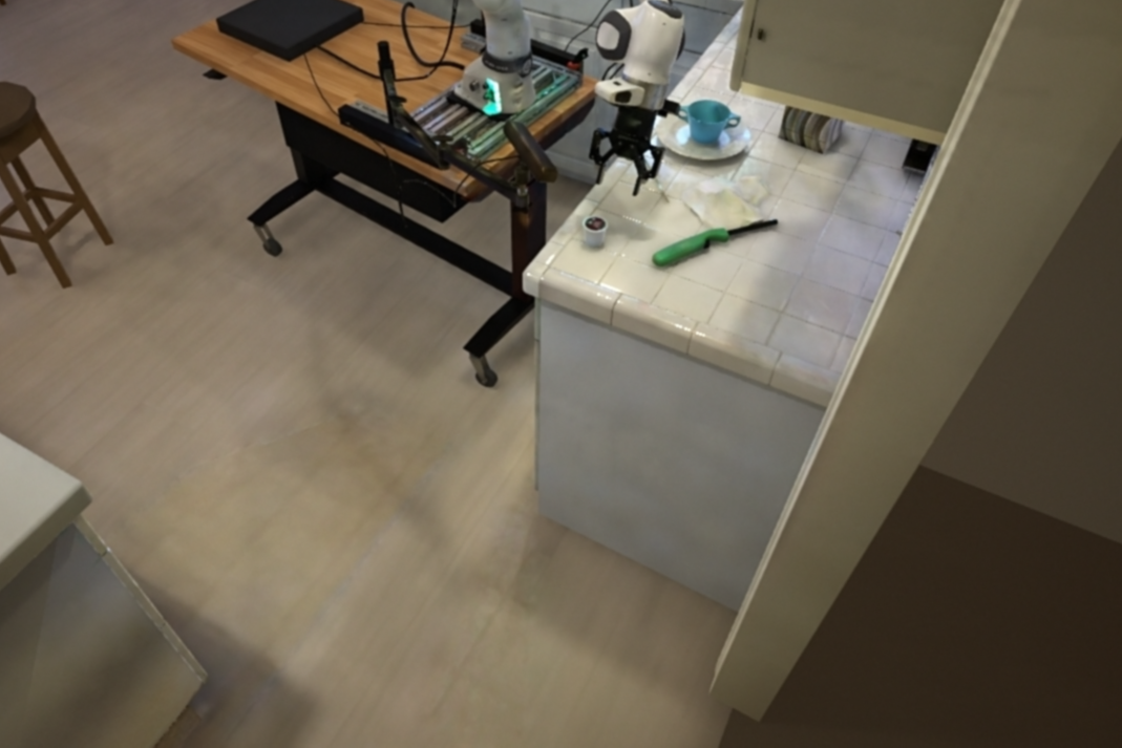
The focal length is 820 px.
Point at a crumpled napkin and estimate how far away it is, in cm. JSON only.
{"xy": [714, 195], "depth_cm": 171.1}
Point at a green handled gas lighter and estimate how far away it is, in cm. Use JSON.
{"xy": [680, 250], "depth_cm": 160.9}
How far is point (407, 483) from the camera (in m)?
2.362
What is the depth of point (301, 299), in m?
2.881
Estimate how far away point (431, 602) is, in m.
2.116
